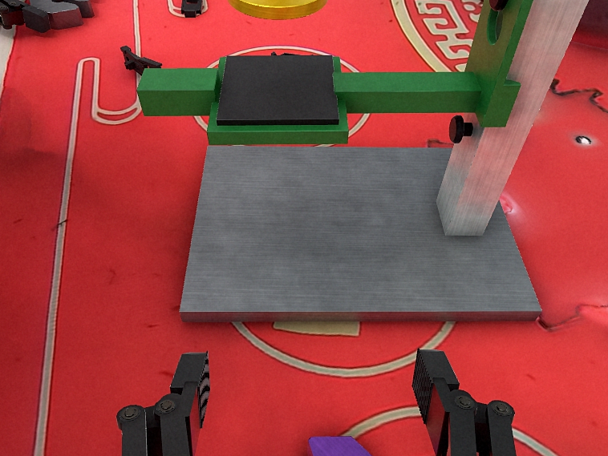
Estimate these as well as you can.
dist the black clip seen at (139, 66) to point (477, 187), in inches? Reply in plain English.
I'd say 11.0 inches.
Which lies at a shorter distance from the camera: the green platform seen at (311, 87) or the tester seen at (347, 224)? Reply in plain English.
Going with the green platform.
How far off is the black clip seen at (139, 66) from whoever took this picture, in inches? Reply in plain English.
Roughly 15.6 inches from the viewpoint.
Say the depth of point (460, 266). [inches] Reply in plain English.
It's about 10.8 inches away.
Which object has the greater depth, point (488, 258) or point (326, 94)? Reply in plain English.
Point (488, 258) is the farther one.
